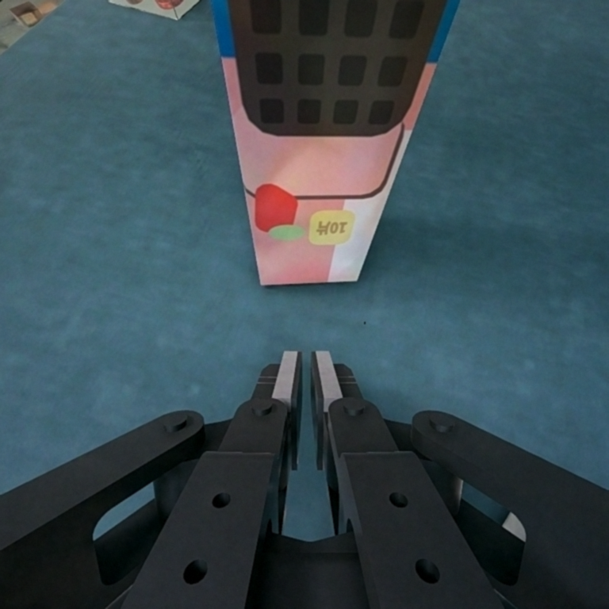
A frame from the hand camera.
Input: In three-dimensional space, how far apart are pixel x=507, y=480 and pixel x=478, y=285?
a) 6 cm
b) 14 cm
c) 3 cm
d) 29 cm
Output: b)
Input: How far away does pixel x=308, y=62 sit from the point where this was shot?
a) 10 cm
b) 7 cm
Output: b)
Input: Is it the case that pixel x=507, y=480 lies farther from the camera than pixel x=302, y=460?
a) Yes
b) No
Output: b)
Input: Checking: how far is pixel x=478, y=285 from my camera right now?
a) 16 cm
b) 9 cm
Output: a)
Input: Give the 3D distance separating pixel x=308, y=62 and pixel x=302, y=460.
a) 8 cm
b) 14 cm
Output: b)
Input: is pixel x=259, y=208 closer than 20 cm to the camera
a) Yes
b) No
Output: a)
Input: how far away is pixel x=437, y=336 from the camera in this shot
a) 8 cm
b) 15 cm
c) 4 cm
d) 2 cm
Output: b)
